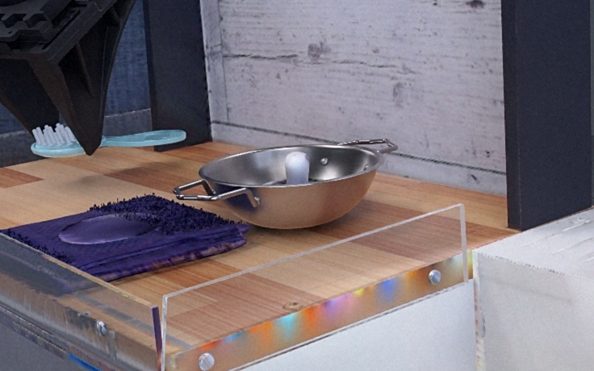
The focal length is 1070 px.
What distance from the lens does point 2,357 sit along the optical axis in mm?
550

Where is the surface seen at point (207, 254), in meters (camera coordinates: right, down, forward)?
(-0.043, 0.033, 0.518)

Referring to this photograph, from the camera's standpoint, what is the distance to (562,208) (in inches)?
21.29

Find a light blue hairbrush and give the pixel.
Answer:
(63, 137)

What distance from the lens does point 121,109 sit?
2.734ft

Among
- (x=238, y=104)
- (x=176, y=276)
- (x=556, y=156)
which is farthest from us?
(x=238, y=104)

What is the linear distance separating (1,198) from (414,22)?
282 millimetres

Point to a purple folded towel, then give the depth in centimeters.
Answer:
(86,240), 52.8 centimeters

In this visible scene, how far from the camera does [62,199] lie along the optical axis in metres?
0.66

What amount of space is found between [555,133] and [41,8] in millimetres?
302

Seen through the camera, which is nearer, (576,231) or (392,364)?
(392,364)

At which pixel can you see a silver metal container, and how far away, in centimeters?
(313, 204), 52.9 centimeters

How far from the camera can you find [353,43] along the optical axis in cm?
66.4

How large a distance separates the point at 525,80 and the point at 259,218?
0.15m

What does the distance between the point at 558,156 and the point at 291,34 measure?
0.24 meters

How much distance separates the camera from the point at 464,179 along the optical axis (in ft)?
2.01

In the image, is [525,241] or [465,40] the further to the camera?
[465,40]

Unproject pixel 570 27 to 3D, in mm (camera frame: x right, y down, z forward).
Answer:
(135, -78, 525)

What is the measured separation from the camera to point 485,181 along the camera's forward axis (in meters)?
0.60

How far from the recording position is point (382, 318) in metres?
0.47
